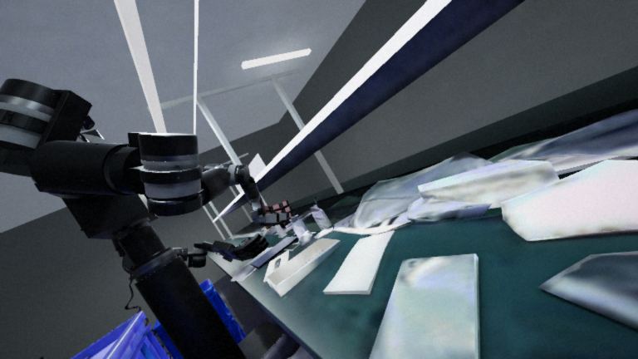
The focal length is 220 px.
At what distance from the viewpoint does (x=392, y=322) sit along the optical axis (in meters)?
0.329

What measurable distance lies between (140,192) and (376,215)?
2.068 feet

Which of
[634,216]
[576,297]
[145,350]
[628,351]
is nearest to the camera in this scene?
[628,351]

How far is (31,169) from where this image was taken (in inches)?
16.46

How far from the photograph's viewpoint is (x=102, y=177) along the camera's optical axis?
0.413 m

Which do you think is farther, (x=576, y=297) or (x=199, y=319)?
(x=199, y=319)

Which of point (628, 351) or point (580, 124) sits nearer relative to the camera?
point (628, 351)

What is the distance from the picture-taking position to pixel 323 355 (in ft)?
1.153

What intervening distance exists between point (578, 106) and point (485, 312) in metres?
0.847

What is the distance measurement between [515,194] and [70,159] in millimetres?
852

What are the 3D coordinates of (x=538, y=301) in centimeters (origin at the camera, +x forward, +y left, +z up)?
(25.3, -24.9, -13.8)

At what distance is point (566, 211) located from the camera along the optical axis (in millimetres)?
321

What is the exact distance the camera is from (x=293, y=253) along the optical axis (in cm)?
93.1

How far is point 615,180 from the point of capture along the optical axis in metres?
0.304

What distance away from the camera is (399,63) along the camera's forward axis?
0.492 metres

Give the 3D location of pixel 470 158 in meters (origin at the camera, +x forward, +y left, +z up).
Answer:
(0.608, -0.413, 0.058)

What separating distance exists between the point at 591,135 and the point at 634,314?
386mm
